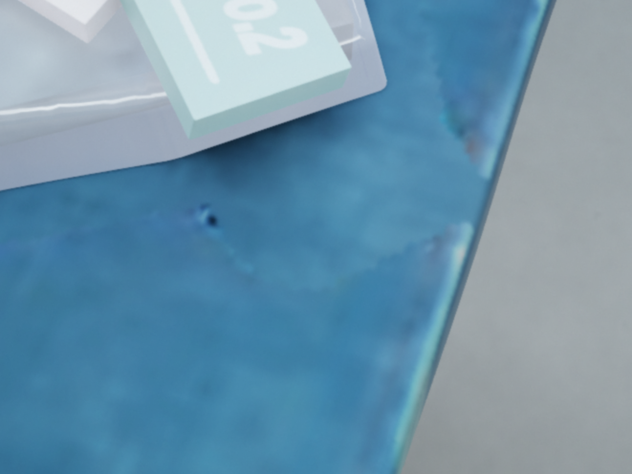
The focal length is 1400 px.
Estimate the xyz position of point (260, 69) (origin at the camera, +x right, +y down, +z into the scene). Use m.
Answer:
(-0.016, -0.048, 0.397)

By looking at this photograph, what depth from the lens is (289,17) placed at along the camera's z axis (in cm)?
40.6

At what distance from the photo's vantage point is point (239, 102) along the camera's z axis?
1.282 feet

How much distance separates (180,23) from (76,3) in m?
0.033

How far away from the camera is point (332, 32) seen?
1.337 feet

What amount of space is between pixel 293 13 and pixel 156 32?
0.134ft

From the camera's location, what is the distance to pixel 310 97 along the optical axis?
40.9 centimetres

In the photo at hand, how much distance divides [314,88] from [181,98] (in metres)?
0.040

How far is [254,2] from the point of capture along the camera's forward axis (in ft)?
1.332

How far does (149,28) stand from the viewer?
0.395 metres

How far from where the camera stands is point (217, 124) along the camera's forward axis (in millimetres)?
395

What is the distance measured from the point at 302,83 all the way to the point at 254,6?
0.028 m

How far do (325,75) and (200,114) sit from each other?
0.129 feet

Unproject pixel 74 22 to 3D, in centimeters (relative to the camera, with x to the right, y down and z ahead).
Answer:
(-7.0, -6.2, 40.6)

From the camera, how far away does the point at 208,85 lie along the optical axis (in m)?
0.391

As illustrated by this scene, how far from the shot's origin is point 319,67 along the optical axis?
1.317ft

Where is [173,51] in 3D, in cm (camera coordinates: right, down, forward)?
(-4.0, -5.2, 39.3)
